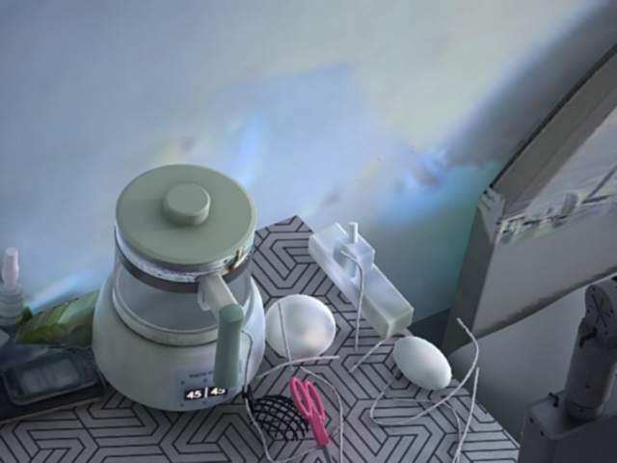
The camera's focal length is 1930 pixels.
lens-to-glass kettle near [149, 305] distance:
1.95 m
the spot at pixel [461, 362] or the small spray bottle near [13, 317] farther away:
The spot at pixel [461, 362]
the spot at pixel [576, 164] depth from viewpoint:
2.37 m
